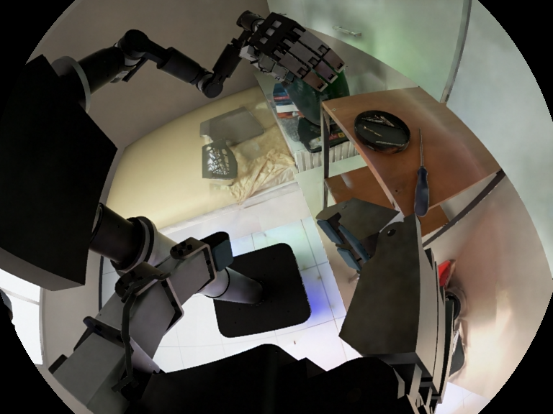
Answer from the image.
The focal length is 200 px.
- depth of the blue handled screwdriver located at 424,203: 24 cm
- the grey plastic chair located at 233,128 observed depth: 156 cm
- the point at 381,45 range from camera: 27 cm
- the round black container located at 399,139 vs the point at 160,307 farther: the round black container located at 399,139
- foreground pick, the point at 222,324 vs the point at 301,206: the point at 222,324
